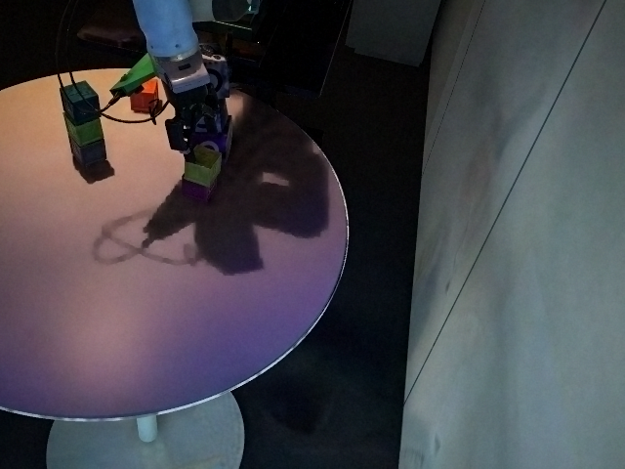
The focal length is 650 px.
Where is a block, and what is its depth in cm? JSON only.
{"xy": [207, 159], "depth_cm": 125.2}
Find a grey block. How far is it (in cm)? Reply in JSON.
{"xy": [95, 156], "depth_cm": 134.4}
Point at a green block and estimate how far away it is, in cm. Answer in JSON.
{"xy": [80, 137], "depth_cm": 129.0}
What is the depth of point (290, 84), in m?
1.679
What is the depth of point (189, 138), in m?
1.183
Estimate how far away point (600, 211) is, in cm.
99.9
